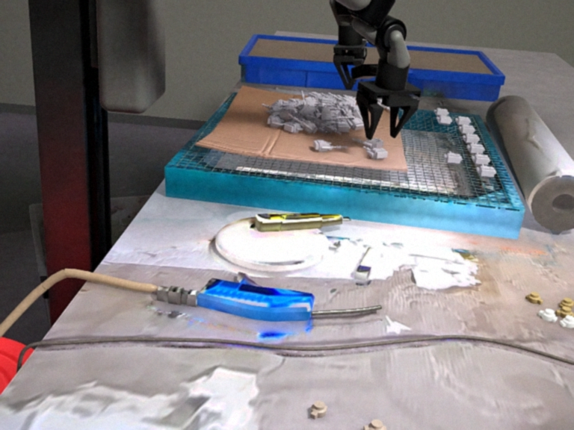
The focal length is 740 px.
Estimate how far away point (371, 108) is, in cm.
131.3
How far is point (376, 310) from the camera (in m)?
0.982
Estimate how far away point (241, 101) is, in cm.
171.1
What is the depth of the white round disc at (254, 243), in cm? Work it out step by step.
Actual size ~ 17.3 cm
Opposite edges: (216, 236), (324, 256)
Apparent size = sqrt((324 - 216)**2 + (256 - 236)**2) = 110 px
Depth = focal length * actual size / apparent size = 740 * 17.3 / 110 = 116.4 cm
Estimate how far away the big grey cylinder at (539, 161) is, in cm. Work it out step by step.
Actual size ~ 10.4 cm
Opposite edges: (512, 175), (564, 149)
Apparent size = sqrt((564 - 512)**2 + (175 - 149)**2) = 58 px
Depth = focal length * actual size / apparent size = 740 * 10.4 / 58 = 132.7 cm
